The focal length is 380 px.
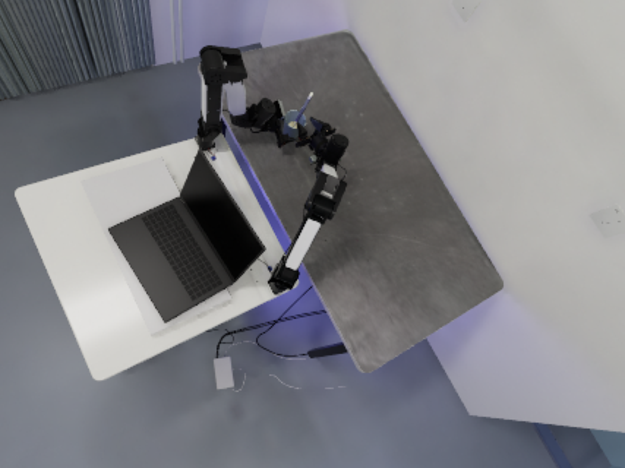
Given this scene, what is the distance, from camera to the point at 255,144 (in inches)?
60.03

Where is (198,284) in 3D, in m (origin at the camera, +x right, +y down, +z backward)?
(-0.372, 0.168, -1.209)

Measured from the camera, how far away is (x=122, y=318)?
115.0cm

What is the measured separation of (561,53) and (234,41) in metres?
1.96

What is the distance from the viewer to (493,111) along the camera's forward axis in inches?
56.36

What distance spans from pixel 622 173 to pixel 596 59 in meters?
0.33

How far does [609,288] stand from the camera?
1293 millimetres

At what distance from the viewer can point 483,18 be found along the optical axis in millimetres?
1353

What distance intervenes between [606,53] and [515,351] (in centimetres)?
119.9

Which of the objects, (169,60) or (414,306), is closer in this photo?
(414,306)

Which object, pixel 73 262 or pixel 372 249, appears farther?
pixel 372 249

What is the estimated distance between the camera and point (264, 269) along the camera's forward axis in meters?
1.35

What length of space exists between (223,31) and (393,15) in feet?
3.98

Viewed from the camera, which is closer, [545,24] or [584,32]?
[584,32]

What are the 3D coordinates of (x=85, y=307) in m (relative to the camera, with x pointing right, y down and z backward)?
(-0.698, 0.231, -1.130)

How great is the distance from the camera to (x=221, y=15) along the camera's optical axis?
2.32 meters

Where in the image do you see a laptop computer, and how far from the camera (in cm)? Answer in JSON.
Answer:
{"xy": [196, 231], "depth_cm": 127.2}

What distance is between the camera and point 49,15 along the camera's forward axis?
1779 mm
